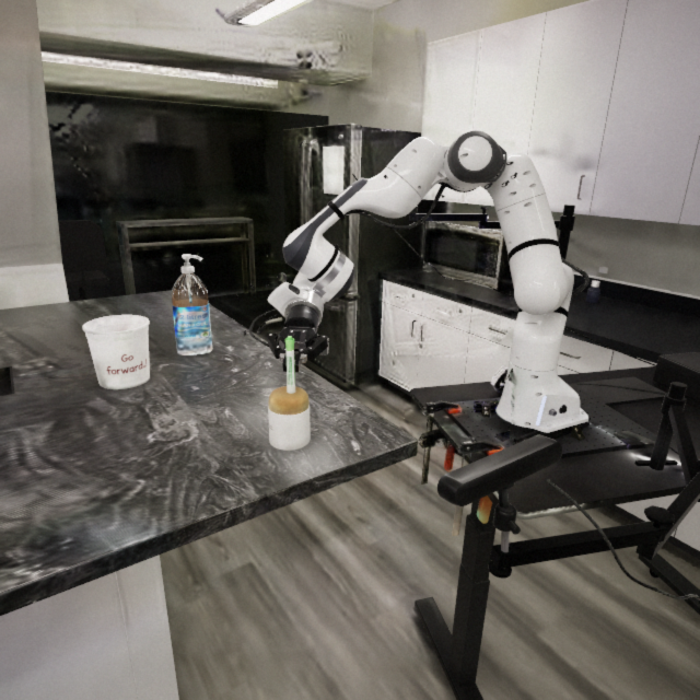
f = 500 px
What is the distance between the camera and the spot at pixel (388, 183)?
3.6ft
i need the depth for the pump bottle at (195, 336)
4.9ft
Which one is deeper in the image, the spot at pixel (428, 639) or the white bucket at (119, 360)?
the spot at pixel (428, 639)
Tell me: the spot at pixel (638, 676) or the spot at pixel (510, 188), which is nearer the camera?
the spot at pixel (510, 188)
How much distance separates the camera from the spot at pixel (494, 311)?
8.5ft
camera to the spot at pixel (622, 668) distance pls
5.4ft
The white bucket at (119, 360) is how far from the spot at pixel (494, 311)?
6.3ft
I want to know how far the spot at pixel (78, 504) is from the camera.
2.8ft
